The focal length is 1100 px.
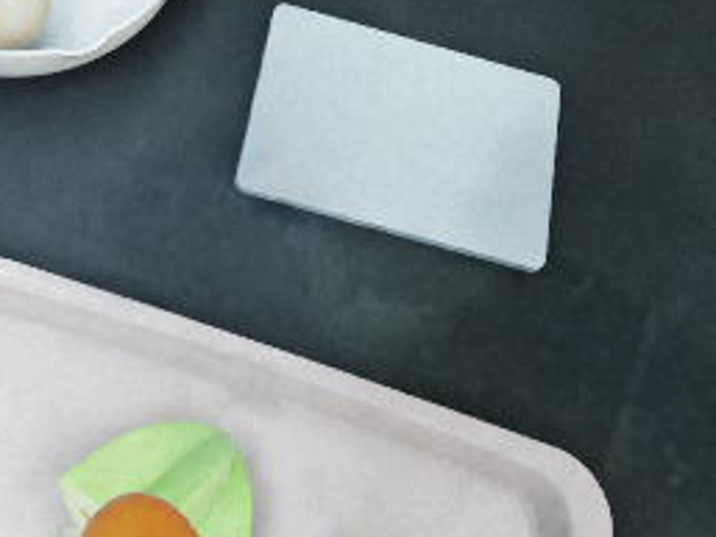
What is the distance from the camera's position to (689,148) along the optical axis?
39.9 cm

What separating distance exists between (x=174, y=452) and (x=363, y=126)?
129 mm

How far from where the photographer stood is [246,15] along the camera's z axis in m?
0.363

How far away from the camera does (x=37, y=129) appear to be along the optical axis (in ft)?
1.073

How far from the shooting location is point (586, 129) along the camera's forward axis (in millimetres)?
389

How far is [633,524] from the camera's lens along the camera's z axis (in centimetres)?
34.7

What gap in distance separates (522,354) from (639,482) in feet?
0.158

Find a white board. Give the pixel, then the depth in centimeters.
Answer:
(369, 157), 35.4 centimeters

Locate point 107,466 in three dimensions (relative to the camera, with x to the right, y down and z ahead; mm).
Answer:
(-63, 49, 272)

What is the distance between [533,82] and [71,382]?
0.185 metres

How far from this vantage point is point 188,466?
27.6 cm

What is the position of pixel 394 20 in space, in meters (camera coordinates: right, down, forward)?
(0.012, -0.085, 0.380)

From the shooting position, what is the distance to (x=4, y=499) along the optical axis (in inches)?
11.36

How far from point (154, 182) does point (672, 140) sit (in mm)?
179

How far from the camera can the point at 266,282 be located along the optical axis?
335mm
